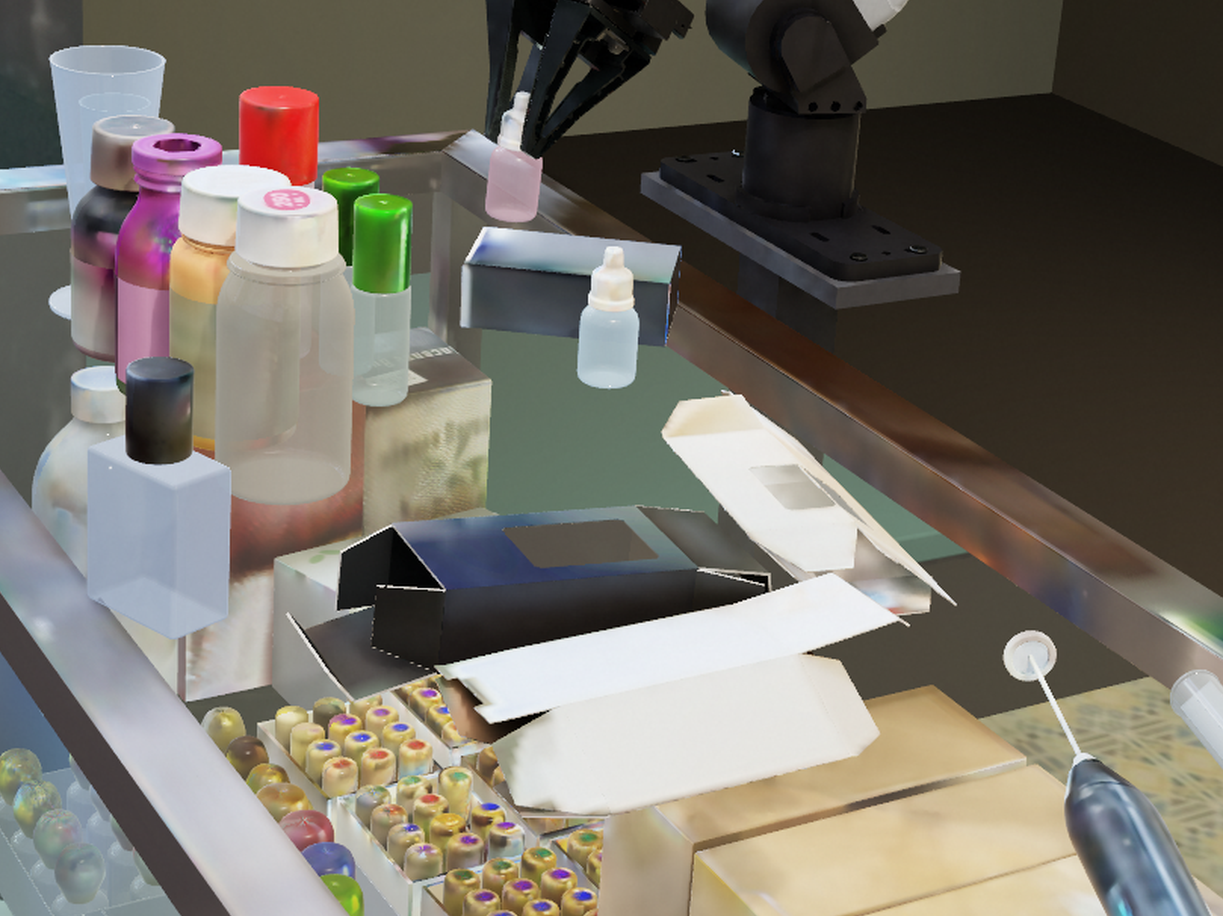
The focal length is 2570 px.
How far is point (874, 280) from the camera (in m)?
1.360
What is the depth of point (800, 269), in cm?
137.3
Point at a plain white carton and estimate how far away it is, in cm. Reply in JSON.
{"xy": [774, 708], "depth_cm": 89.6}
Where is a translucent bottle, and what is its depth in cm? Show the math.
Location: (271, 372)
Endpoints: (280, 504), (287, 267)
Span in pixels = √((287 - 280)² + (504 - 267)²) = 237 px
True span ≈ 9.9 cm
Distance from the camera = focal length × true span / span in pixels = 2570 × 9.9 / 237 = 107.4 cm
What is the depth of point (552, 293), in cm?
124.9
